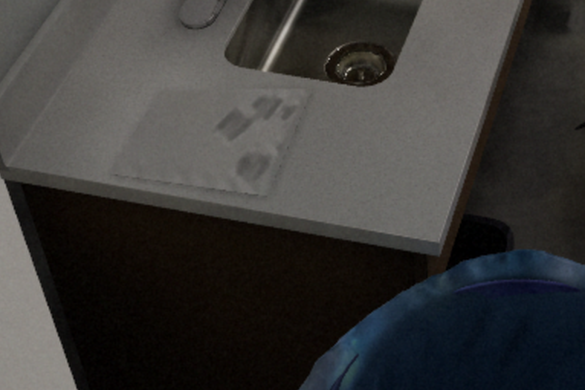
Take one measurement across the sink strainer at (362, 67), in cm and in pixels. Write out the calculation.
True size ≈ 8.0 cm
Edge pixels: (336, 67), (384, 67)
Size in the image = 384 − 336 = 48 px
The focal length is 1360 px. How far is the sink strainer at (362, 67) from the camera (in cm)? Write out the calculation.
Distance from the camera = focal length × true size ÷ size in the image = 1360 × 8.0 ÷ 48 = 226.7 cm
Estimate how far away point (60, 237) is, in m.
1.998
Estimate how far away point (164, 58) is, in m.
2.048
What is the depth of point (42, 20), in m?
1.952
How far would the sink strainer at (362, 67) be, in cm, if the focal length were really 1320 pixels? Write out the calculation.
Distance from the camera = focal length × true size ÷ size in the image = 1320 × 8.0 ÷ 48 = 220.0 cm
